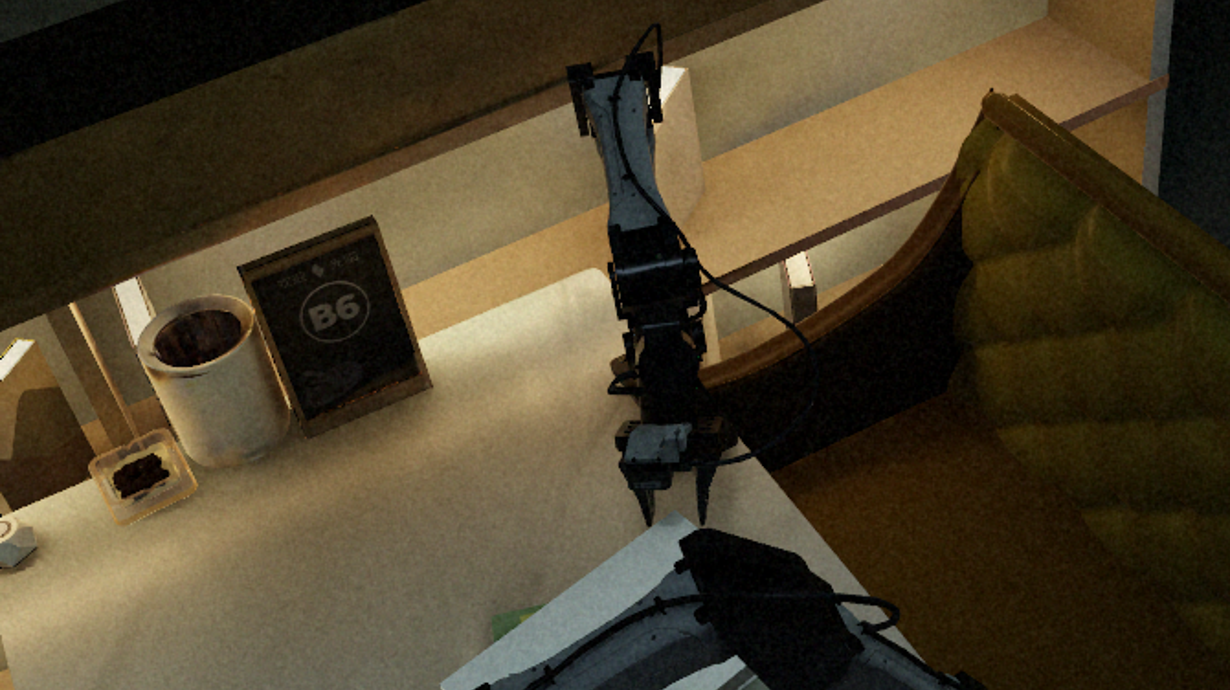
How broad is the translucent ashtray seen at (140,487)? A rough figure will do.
0.1 metres

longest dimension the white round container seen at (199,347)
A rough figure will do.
0.2 metres

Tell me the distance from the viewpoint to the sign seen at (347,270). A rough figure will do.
1.8 metres

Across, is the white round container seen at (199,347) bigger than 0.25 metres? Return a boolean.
false

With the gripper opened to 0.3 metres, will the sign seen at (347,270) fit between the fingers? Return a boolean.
true

